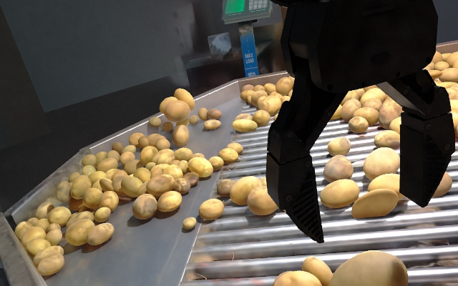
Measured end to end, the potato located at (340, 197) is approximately 0.059m.
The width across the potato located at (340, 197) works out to 0.038m.
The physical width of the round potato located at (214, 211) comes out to 0.038m.
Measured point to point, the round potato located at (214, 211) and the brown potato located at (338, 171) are 0.199m apart.
